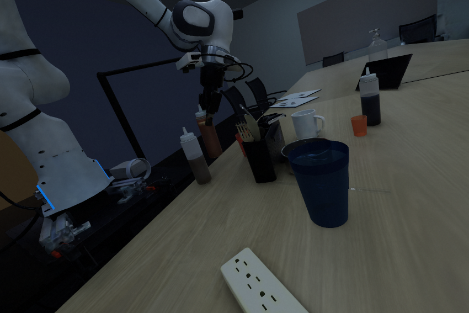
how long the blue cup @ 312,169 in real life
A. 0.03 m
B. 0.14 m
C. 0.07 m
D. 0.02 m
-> B
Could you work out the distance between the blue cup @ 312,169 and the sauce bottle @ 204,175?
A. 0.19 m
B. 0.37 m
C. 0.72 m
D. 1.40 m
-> B
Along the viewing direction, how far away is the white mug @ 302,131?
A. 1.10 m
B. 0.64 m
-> B
